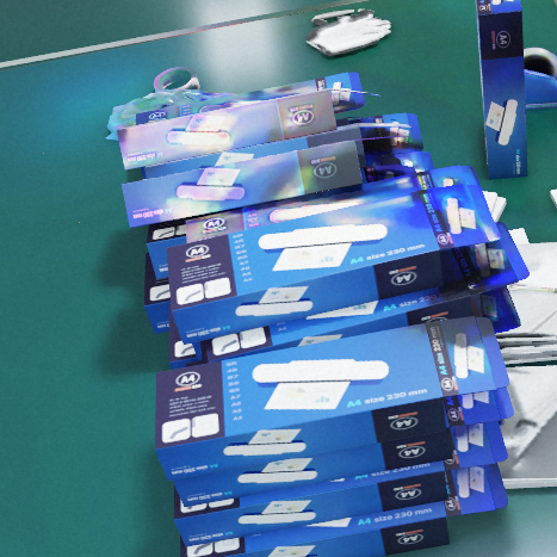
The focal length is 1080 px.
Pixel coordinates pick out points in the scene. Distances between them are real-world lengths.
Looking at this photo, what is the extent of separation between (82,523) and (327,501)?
407 millimetres

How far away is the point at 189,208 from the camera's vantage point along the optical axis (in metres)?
1.631

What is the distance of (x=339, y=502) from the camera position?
1.433 m

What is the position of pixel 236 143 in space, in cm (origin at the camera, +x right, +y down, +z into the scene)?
(-6.9, -22.4, 177.7)

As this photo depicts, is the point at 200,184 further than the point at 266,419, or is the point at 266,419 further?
the point at 200,184

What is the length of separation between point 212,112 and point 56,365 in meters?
0.509

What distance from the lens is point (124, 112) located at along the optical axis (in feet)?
7.520

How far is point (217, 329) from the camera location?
1.446m

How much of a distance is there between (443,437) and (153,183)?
58.5 centimetres

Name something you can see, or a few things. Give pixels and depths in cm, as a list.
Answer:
- flat blue carton [274,277]: 142.1 cm

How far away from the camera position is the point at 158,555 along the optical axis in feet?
5.107

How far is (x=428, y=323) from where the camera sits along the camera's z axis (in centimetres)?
140.5

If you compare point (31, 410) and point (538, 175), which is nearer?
point (31, 410)

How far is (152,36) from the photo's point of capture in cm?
259.3

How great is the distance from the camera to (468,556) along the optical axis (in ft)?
4.801

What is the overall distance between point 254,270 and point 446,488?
0.384 metres

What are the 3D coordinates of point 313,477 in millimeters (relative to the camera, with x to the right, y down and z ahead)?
(45, 259, 1416)
